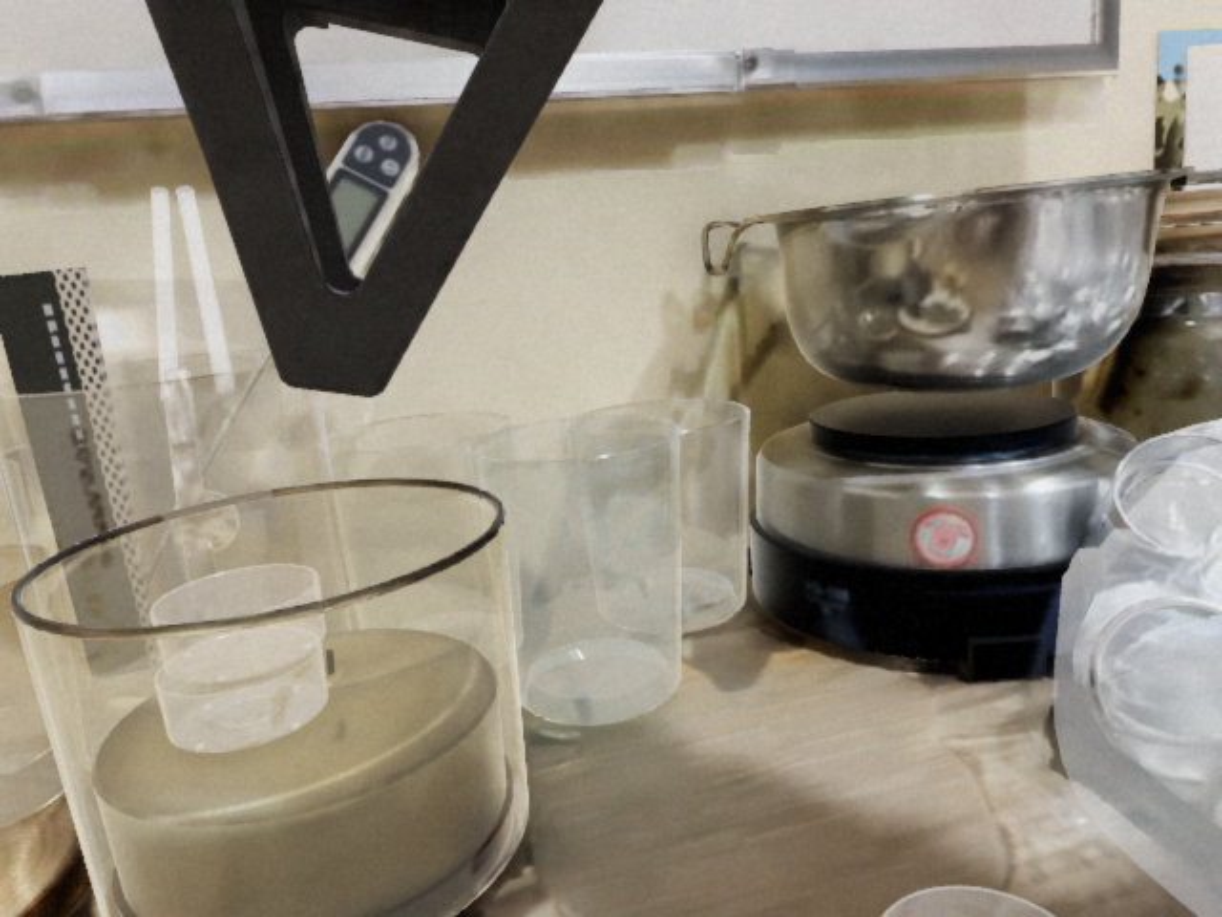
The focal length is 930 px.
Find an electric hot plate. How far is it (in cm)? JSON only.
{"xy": [860, 558], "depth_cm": 30.2}
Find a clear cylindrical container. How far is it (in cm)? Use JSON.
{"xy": [400, 677], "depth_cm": 18.2}
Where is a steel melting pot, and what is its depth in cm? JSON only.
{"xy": [1051, 293], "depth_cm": 27.1}
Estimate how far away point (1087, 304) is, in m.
0.275
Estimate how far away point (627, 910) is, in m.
0.204
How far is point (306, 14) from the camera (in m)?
0.166
